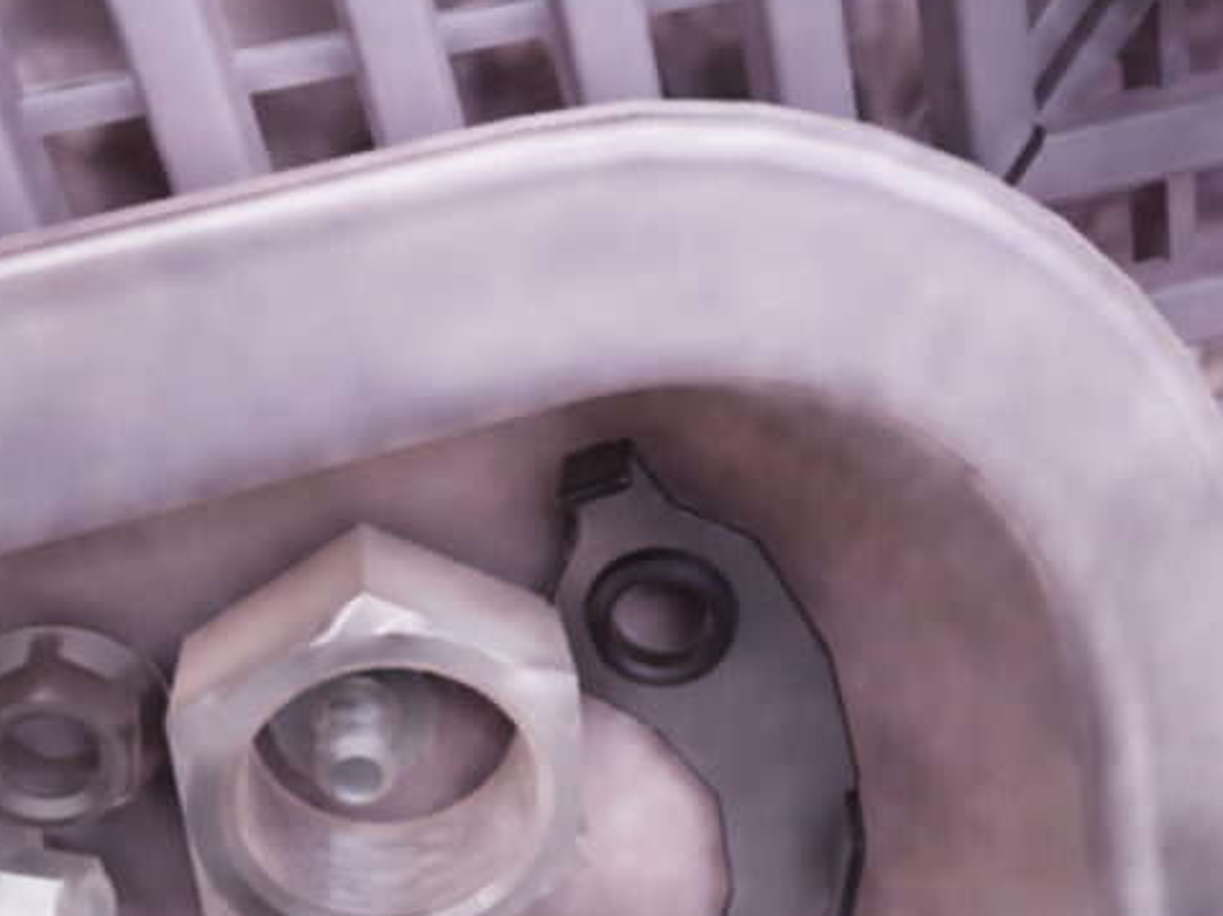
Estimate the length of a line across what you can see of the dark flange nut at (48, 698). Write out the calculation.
Real size ~ 1.3 cm
Edges: (21, 624), (94, 818)
Size in the image = sqrt((94 - 21)**2 + (818 - 624)**2) = 207 px
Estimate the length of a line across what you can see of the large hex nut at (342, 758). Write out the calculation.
Real size ~ 2.4 cm
Edges: (179, 792), (580, 710)
Size in the image = sqrt((580 - 179)**2 + (792 - 710)**2) = 409 px
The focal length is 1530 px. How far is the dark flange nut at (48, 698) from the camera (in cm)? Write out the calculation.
Distance = focal length * real size / size in the image = 1530 * 1.3 / 207 = 9.6 cm
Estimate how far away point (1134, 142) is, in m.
0.109
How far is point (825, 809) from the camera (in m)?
0.117
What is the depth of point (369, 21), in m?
0.093
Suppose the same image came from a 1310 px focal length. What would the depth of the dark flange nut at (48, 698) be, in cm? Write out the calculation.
Distance = focal length * real size / size in the image = 1310 * 1.3 / 207 = 8.2 cm
